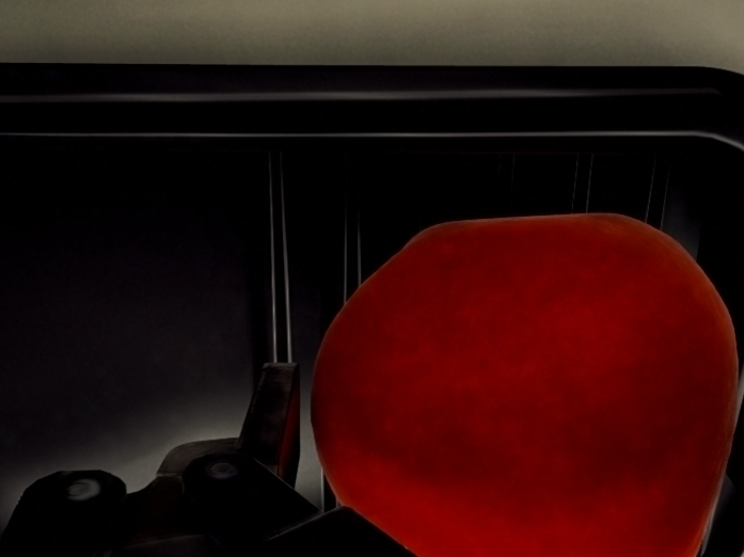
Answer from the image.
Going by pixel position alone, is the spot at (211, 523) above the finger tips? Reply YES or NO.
NO
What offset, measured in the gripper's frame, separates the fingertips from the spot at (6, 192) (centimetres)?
Left: 11.5 centimeters, up: 3.3 centimeters, forward: 3.3 centimeters
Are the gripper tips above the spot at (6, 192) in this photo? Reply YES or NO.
NO
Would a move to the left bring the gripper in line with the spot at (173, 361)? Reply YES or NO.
YES
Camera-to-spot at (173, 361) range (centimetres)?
~21.0 centimeters
